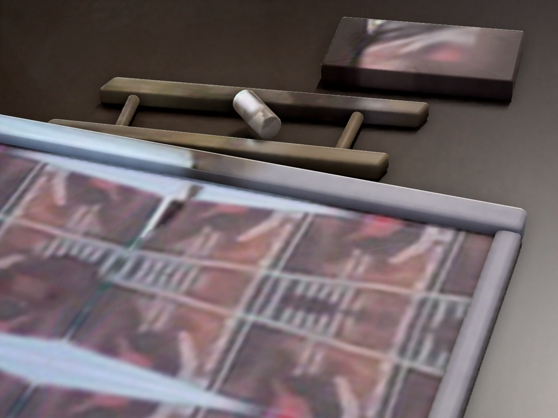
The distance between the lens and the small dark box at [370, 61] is 30.4 inches.
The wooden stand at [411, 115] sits 28.9 inches from the camera.
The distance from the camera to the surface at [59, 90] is 30.9 inches.
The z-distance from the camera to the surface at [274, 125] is 28.2 inches.
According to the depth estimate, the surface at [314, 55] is 31.8 inches from the camera.
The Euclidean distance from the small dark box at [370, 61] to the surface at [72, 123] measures 6.9 inches.
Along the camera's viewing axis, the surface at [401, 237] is 25.4 inches out.
